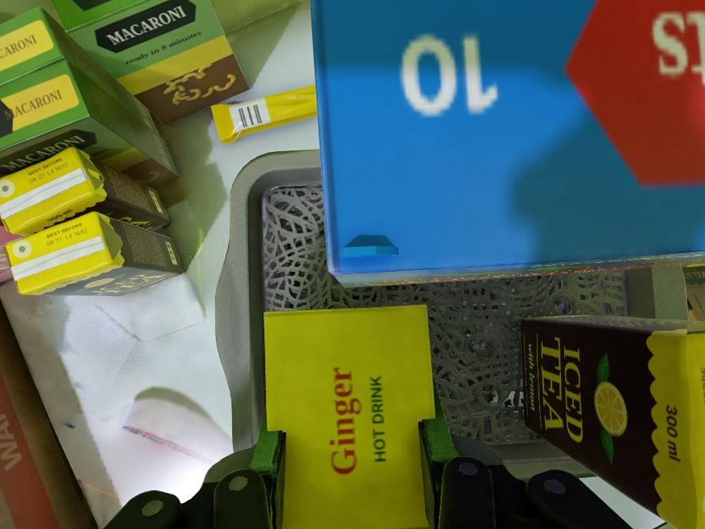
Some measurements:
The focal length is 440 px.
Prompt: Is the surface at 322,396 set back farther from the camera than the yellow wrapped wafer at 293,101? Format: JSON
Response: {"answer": false}

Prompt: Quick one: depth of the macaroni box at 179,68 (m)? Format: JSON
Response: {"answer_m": 0.358}

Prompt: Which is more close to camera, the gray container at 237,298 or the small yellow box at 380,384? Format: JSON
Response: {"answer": "small yellow box"}

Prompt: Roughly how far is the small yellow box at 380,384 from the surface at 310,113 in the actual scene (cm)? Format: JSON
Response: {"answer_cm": 34.4}

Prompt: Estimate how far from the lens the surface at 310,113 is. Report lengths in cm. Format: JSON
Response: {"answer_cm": 42.0}

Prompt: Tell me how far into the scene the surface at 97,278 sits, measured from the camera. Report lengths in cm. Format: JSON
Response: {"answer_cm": 31.7}

